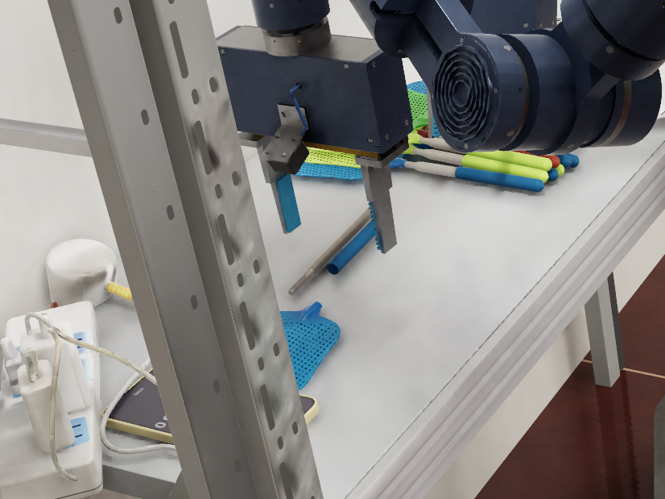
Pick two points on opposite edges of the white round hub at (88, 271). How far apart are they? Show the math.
Physical span: about 5.9 cm
Edges: (47, 273), (116, 271)
Span in the image = sqrt((116 - 47)^2 + (273 - 271)^2) = 69 px
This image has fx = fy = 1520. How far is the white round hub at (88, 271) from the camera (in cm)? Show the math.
Depth = focal length * physical span / span in the image = 1520 * 5.9 / 69 = 130.0 cm
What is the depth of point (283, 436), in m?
0.950
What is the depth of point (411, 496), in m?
1.097
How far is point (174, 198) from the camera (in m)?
0.856
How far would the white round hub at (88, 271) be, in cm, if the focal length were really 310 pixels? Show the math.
Depth = focal length * physical span / span in the image = 310 * 5.9 / 69 = 26.5 cm
